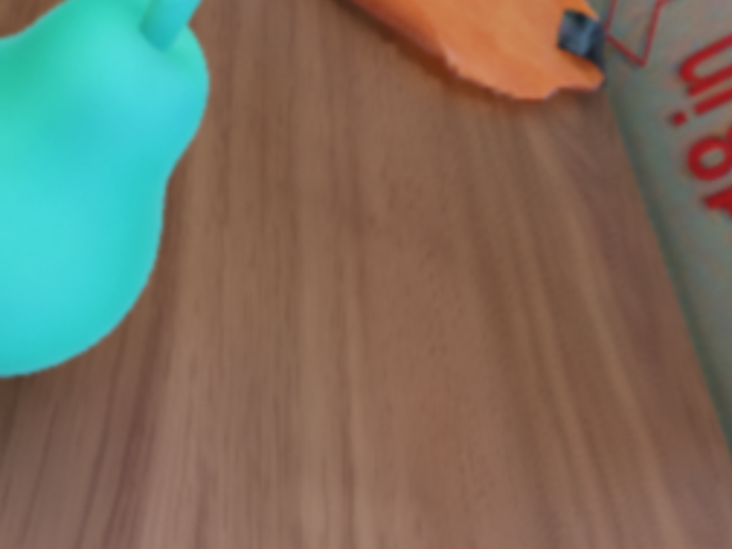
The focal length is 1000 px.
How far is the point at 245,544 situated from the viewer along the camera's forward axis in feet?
0.489

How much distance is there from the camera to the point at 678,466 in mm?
274

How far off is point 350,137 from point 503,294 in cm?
5.4

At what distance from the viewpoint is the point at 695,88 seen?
1.255ft

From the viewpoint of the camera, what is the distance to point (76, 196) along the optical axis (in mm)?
101

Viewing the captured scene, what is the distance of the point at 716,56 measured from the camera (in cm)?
38.4

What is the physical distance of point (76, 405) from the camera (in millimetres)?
137

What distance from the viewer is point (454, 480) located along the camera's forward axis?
197 mm

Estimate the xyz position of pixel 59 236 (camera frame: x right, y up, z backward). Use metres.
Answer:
(-0.033, 0.004, -0.103)

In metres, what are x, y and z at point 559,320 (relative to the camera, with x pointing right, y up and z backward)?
(0.047, -0.011, -0.267)

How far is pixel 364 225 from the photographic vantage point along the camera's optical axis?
0.220 metres

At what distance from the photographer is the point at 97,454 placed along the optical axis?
0.446ft

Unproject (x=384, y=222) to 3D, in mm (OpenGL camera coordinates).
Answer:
(3, 12, -227)
